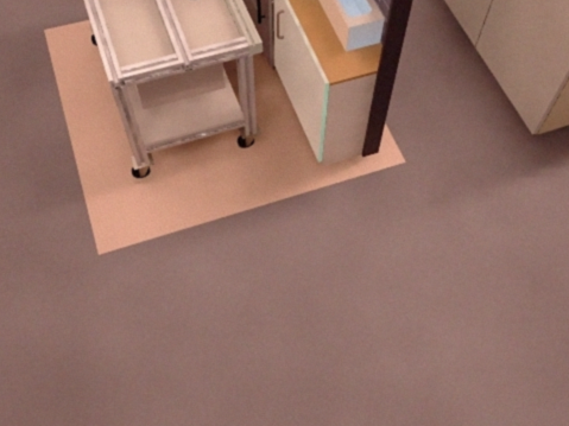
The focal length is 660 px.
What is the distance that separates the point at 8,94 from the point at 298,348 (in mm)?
1384

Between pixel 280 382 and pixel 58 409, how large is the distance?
0.613m

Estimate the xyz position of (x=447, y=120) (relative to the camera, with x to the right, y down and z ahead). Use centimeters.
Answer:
(59.1, -33.6, 236.5)

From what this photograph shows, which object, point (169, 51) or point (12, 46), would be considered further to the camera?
point (12, 46)

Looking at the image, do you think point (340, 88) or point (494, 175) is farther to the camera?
point (494, 175)

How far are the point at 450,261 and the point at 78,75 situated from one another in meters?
1.483

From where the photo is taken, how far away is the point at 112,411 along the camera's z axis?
6.137 ft

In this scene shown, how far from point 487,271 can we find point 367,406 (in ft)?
1.917

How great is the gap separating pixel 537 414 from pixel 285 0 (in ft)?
4.726

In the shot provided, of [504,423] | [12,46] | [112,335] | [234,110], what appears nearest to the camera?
[504,423]

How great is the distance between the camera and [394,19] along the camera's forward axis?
172.3cm

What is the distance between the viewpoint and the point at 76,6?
2619 mm

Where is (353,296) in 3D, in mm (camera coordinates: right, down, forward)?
(213, 256, 2035)

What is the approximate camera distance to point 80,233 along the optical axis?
2.138m

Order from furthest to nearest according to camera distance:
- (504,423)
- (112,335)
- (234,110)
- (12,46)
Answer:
1. (12,46)
2. (234,110)
3. (112,335)
4. (504,423)

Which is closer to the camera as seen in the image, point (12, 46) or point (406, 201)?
point (406, 201)

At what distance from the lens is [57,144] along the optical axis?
7.556ft

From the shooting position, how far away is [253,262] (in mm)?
2089

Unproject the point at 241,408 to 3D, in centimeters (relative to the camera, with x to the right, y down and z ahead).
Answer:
(-11.8, 54.8, 187.2)

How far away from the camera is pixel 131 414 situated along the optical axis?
186.6 cm

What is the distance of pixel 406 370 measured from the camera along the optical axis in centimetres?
192.2

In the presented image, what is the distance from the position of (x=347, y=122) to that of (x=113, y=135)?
2.702ft

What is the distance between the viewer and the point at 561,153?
229.8 centimetres
